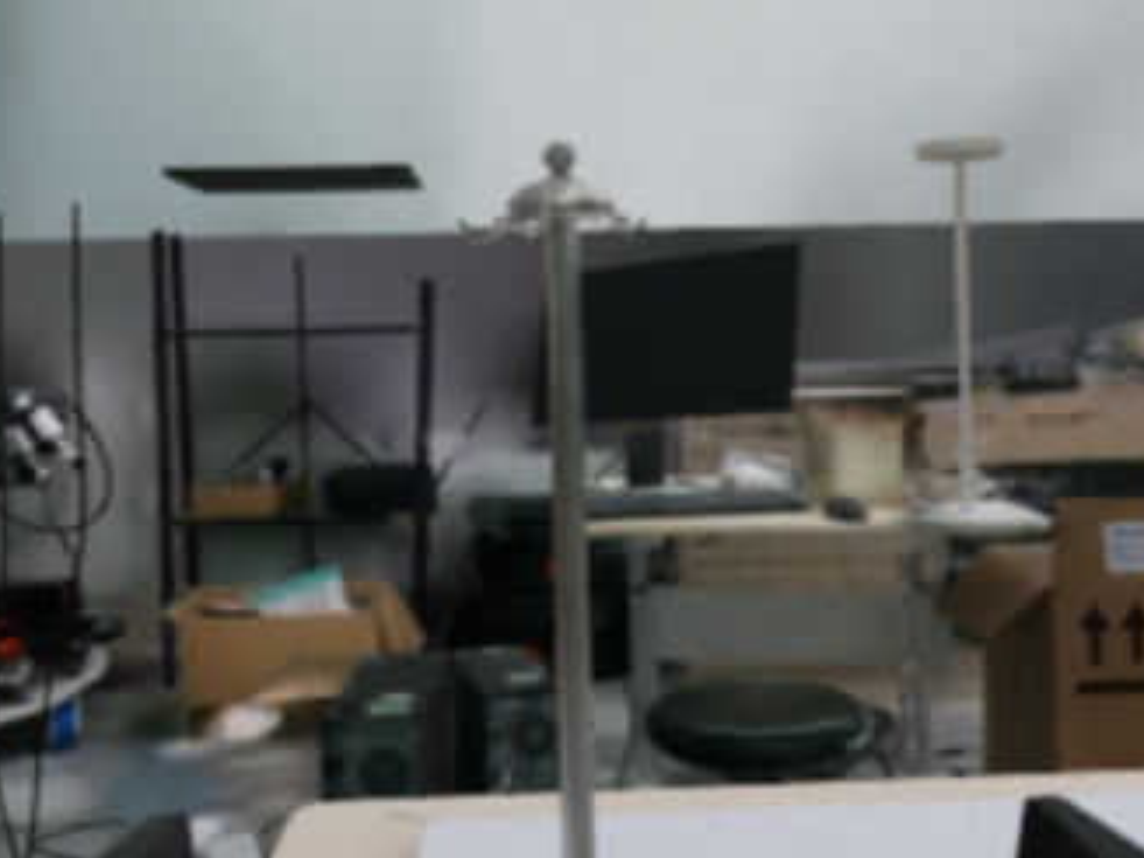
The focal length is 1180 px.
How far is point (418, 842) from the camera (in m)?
0.817
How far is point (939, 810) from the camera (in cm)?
80.4
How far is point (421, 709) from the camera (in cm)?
191.4
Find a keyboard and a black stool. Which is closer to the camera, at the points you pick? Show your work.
Keyboard: at (680, 506), depth ~ 205.4 cm
Black stool: at (764, 744), depth ~ 153.1 cm
Compare the depths: 153.1 < 205.4
Closer to the camera: black stool
